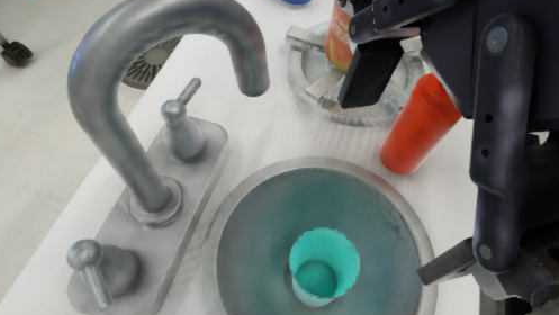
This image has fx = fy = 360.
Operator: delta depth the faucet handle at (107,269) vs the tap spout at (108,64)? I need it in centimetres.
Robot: Approximately 6.1 centimetres.
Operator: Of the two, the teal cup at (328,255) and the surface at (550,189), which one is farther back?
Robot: Looks like the teal cup at (328,255).
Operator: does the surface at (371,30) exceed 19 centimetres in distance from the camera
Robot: No
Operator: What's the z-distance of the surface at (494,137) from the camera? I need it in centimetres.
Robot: Somewhere near 8.6 centimetres.
